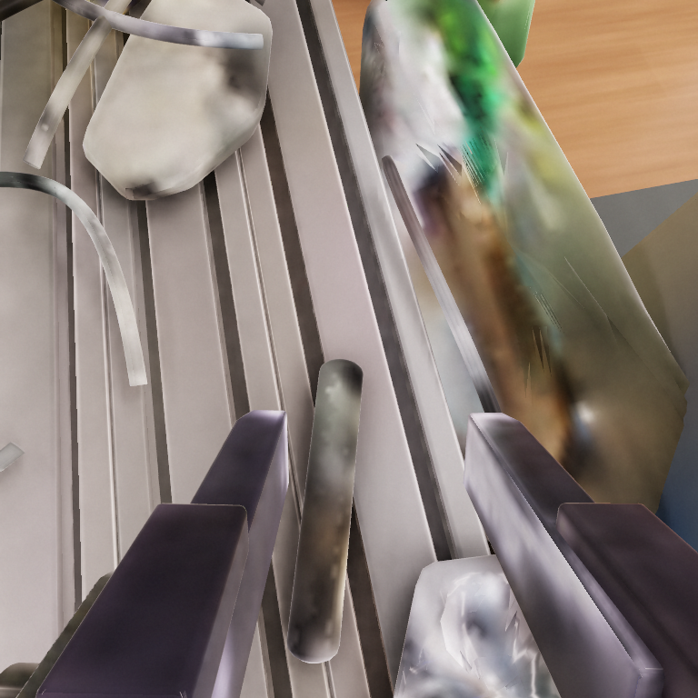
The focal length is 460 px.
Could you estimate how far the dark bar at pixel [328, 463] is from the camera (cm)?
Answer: 14.2 centimeters
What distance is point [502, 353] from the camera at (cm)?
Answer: 27.5 centimeters
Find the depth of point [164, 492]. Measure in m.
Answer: 0.162 meters
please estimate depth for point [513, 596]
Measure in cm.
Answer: 12.8 centimeters
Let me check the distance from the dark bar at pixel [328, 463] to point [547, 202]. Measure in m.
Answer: 0.250 meters
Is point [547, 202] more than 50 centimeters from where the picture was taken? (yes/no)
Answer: no
